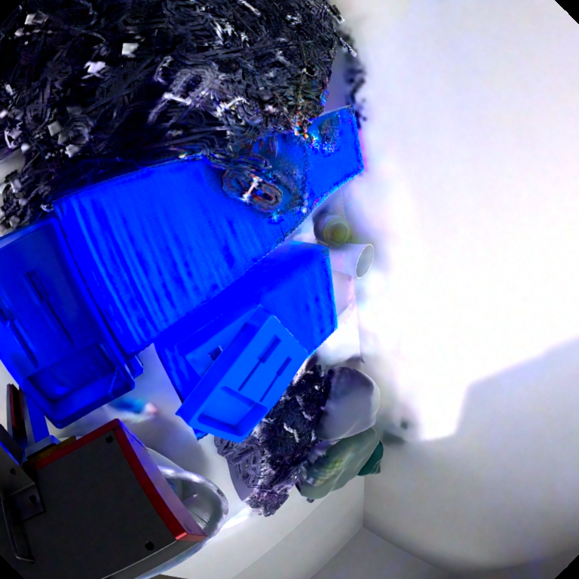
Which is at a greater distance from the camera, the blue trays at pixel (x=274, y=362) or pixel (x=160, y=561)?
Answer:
The blue trays at pixel (x=274, y=362).
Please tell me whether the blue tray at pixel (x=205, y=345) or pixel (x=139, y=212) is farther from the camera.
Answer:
The blue tray at pixel (x=205, y=345).
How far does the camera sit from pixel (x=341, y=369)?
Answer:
60.0 cm.
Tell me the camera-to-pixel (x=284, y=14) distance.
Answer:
18.5 cm.
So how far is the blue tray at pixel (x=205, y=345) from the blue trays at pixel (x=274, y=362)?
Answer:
8.0 cm.
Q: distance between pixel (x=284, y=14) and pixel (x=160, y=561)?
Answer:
45.4 cm.
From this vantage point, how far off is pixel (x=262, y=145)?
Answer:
25.6 cm.
